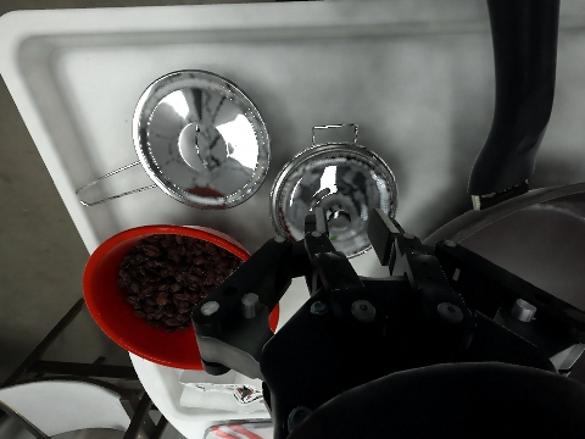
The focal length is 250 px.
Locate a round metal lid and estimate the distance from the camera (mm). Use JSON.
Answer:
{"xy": [206, 120], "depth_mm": 176}

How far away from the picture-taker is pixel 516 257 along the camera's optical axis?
24.4 centimetres

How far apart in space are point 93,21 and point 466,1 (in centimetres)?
22.6

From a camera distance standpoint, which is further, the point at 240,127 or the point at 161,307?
the point at 161,307

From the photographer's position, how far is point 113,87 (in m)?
0.20

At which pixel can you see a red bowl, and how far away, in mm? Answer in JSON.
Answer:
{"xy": [102, 294], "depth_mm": 223}

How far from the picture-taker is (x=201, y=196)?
20.5 centimetres

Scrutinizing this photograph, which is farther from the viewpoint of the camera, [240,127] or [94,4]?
[94,4]

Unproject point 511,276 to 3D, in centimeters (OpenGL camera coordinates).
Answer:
(8.9, -2.3, -9.6)

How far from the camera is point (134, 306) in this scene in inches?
9.74

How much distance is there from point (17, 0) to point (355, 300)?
4.179 feet

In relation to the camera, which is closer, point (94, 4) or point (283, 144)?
point (283, 144)

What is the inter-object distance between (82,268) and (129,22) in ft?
4.59

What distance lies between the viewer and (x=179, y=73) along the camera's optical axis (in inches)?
6.48

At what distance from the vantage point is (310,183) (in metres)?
0.18

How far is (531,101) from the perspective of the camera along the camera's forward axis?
0.403 ft

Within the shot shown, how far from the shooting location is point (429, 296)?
0.250 ft

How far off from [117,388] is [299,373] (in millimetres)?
1194

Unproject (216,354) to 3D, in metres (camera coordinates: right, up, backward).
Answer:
(-0.024, -0.044, -0.083)

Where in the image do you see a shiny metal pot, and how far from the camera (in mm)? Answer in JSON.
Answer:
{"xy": [278, 178], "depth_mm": 185}

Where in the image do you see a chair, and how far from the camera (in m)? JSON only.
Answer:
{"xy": [83, 393], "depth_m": 0.946}
